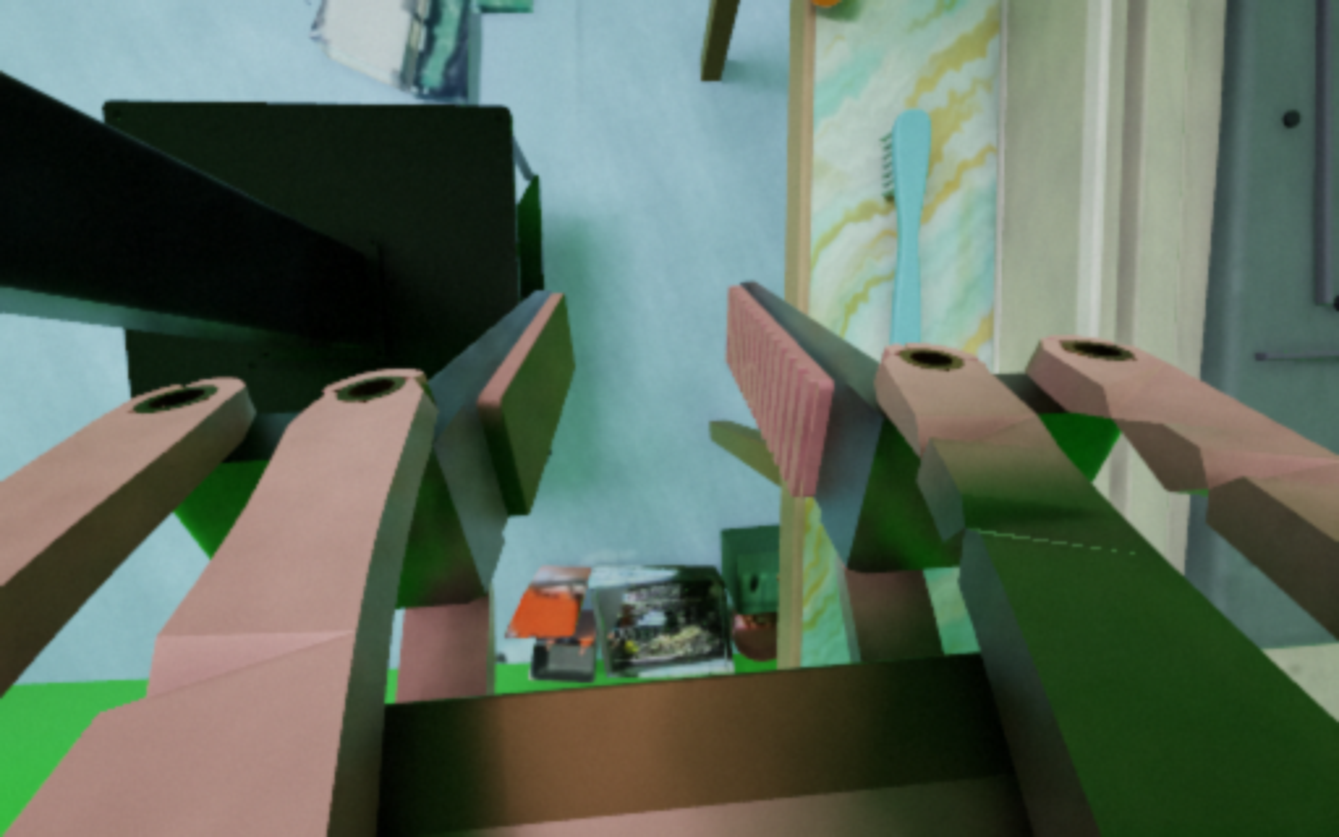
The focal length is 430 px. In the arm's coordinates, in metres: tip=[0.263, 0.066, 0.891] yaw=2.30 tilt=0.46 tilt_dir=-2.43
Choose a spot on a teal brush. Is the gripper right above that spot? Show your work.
Teal brush: at (906, 302)
Where the gripper would land: (644, 386)
Gap right in the picture ≈ 0.119 m
Gap up in the picture ≈ 0.019 m
Picture right, in the arm's axes = (cos(yaw), sin(yaw)) = (cos(2.30), sin(2.30)) = (-0.666, 0.746)
Picture up, in the arm's axes = (-sin(yaw), cos(yaw)) = (-0.746, -0.666)
Move = gap right · picture right + gap up · picture up = 0.119 · (-0.666, 0.746) + 0.019 · (-0.746, -0.666) = (-0.093, 0.076) m
Goal = tip + move = (0.263, 0.066) + (-0.093, 0.076) = (0.170, 0.142) m
Length of the move = √((-0.093)² + 0.076²) = 0.120 m
Lined up (within 0.02 m)? 0.120 ≥ 0.02, so no
